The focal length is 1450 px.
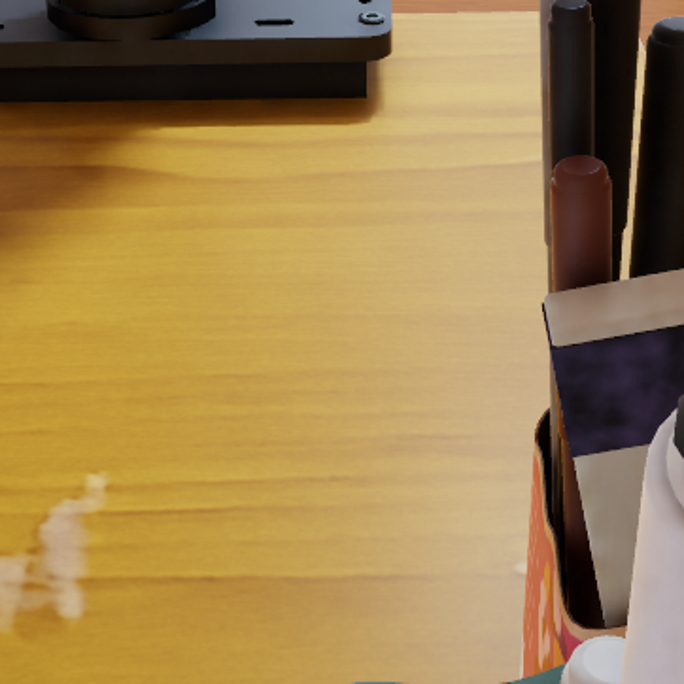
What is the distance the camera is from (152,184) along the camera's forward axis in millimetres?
499

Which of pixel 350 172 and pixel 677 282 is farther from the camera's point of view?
pixel 350 172

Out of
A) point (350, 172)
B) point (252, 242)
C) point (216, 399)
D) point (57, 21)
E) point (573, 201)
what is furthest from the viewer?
point (57, 21)

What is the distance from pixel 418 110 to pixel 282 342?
0.157m

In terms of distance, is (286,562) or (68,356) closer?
(286,562)

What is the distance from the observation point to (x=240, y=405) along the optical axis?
39.6 centimetres

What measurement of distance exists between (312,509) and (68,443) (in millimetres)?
70

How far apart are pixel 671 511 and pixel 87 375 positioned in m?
0.349

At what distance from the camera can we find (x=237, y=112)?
1.783 ft

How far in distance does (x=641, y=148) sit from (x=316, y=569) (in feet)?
0.515

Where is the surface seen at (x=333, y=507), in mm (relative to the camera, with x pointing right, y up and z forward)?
(-2, -41, 362)

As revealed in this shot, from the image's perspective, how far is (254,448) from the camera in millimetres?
381

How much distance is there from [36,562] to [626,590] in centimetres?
18.0

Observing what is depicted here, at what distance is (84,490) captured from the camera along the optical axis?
14.52 inches

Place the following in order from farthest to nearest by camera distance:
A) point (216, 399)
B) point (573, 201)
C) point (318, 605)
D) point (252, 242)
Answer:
point (252, 242), point (216, 399), point (318, 605), point (573, 201)

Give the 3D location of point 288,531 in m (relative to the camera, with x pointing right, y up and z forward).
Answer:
(-0.013, -0.046, 0.355)

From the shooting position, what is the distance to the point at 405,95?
55.3 centimetres

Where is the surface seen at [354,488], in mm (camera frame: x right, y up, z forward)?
(3, -37, 367)

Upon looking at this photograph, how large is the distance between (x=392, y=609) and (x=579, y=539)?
11.8cm

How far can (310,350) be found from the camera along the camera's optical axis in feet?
1.365

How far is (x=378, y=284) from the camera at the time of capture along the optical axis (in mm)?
444

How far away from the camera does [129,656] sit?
0.324m

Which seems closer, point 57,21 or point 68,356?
point 68,356
